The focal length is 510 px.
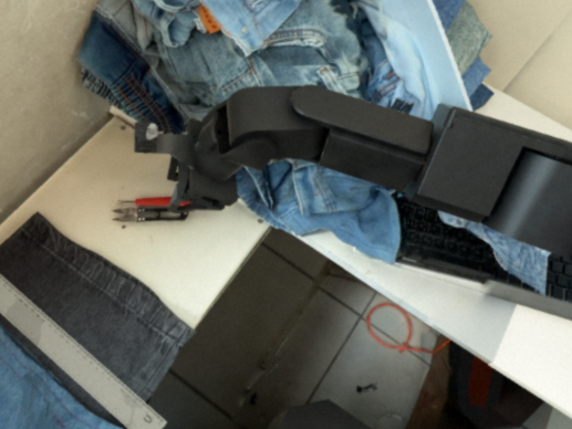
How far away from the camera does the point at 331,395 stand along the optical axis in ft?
4.47

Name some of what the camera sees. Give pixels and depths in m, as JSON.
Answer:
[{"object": "small black thread snips", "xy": [133, 216], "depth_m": 0.689}, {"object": "black denim trousers", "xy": [135, 318], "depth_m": 0.623}, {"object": "clear plastic ruler", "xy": [33, 320], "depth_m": 0.594}]

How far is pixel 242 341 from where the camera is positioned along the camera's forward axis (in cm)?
138.1

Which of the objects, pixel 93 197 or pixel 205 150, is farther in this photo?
pixel 93 197

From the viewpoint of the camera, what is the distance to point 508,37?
34.64 inches

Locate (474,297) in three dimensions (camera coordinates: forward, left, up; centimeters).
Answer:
(74.2, -26.7, -12.0)

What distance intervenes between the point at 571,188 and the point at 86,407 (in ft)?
1.85

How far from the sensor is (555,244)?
1.731 ft

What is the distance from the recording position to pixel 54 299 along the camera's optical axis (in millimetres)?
613

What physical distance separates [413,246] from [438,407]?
2.781 feet

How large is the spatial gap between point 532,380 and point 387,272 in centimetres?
23.6

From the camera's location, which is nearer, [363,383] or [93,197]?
[93,197]

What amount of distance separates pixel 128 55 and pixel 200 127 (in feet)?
0.44

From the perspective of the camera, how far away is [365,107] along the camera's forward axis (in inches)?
21.35

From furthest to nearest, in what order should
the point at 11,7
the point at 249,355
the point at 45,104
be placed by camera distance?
the point at 249,355
the point at 45,104
the point at 11,7

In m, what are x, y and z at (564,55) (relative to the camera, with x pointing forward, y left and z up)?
(0.861, -0.441, 0.251)

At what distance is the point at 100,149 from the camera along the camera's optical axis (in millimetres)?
734

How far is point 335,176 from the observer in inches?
25.88
